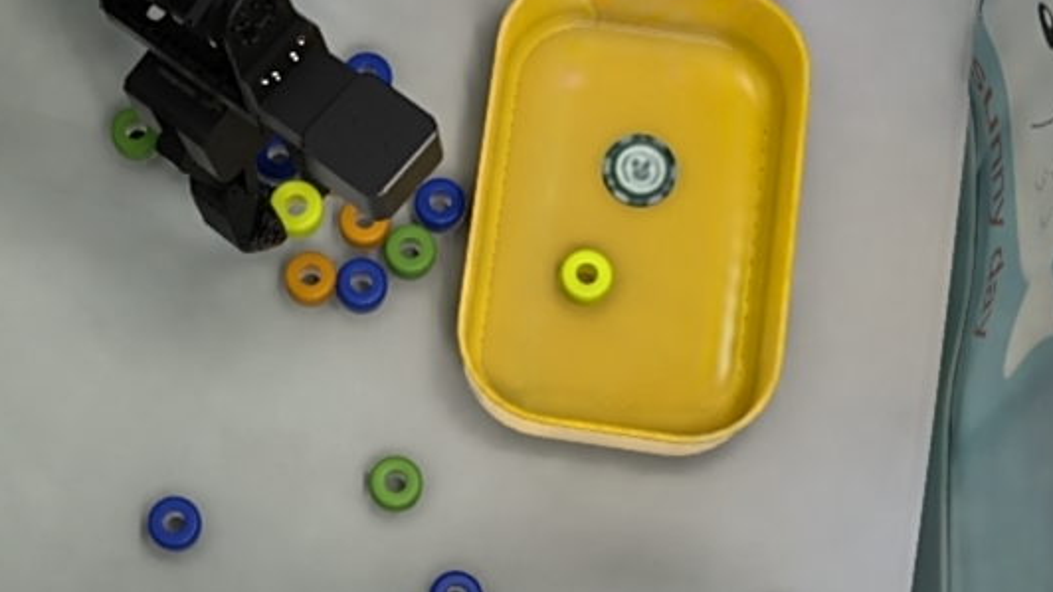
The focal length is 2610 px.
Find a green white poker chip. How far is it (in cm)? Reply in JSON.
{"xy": [632, 171], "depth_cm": 140.6}
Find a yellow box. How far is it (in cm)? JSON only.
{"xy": [711, 268], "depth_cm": 139.2}
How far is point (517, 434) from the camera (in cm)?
136.9
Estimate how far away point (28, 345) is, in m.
1.388
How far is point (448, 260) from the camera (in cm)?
139.9
